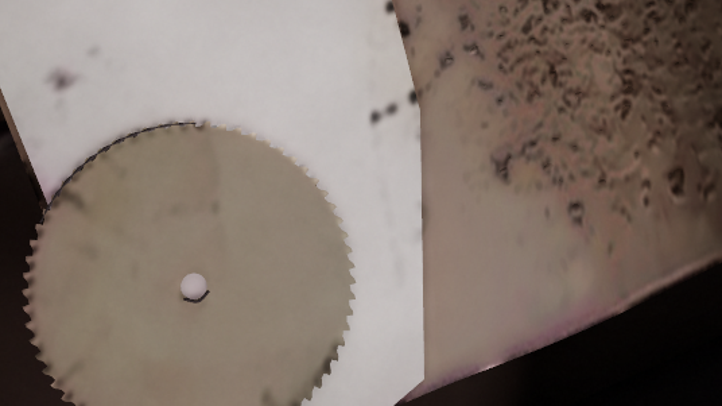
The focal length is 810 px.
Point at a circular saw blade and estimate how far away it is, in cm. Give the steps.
Location: (108, 211)
Edges: (28, 263), (354, 263)
Size in the image = 354 − 28 = 326 px
Physical size ≈ 29.5 cm
Distance from the camera = focal length × physical size / size in the image = 810 × 29.5 / 326 = 73.3 cm
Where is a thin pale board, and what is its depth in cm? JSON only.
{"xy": [113, 10], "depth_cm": 74.4}
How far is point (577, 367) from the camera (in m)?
1.735
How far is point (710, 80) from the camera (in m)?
0.837
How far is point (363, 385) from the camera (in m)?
0.759
